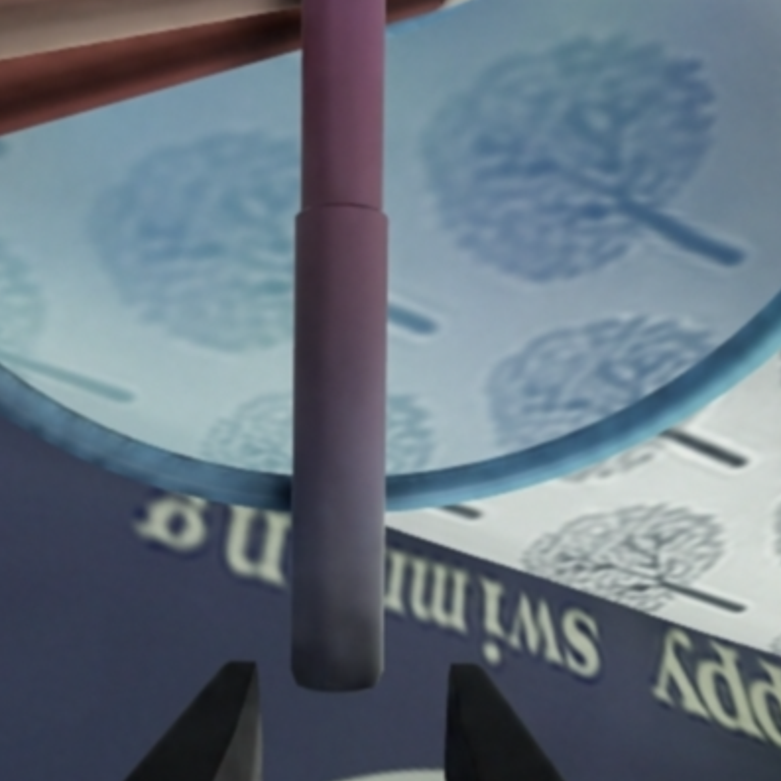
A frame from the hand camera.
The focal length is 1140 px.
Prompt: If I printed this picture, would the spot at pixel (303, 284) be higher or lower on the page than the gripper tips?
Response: higher

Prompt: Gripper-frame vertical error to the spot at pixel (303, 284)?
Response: 3.8 cm up

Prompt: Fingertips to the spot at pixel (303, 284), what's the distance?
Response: approx. 4.3 cm

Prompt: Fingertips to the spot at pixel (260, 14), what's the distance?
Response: approx. 7.4 cm

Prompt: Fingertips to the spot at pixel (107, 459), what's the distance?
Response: approx. 3.5 cm

